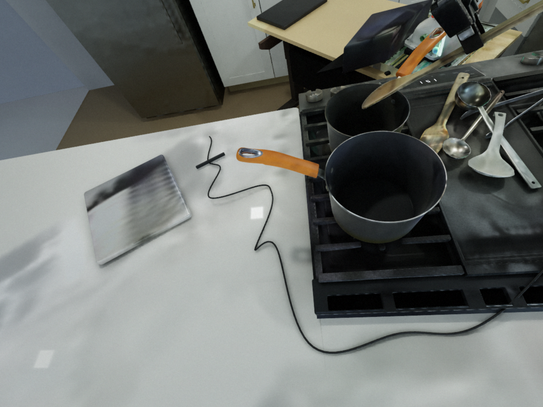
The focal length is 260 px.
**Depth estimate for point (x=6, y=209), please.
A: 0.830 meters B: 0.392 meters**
A

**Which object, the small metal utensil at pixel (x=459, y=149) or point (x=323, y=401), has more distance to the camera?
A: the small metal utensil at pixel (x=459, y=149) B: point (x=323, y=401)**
A

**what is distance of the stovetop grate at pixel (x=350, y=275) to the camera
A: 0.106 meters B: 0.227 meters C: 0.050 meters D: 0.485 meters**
D

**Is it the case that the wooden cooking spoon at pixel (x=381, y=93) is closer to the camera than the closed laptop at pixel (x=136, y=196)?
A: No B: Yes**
B

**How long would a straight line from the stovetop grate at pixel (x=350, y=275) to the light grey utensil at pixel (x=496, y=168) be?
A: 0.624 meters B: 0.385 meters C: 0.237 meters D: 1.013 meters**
B

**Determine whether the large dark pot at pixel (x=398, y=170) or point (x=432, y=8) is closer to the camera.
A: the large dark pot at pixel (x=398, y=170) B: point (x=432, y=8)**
B

